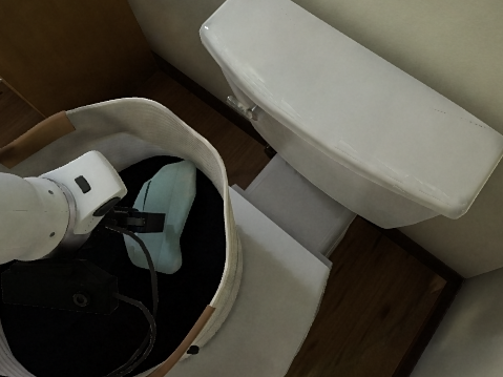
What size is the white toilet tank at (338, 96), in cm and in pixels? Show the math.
Physical size ~ 47.7 cm
Endpoints: (211, 16), (482, 187)
Size in pixels = sqrt((482 - 211)**2 + (187 - 16)**2) = 320 px
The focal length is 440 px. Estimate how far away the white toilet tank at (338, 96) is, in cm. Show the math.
Distance from the camera = focal length * physical size / size in pixels = 440 * 47.7 / 320 = 65.6 cm
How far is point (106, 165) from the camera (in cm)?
49.8
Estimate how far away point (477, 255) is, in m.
1.050
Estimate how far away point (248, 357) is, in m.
0.820
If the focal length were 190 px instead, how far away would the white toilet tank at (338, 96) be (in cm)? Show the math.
Distance from the camera = focal length * physical size / size in pixels = 190 * 47.7 / 320 = 28.3 cm
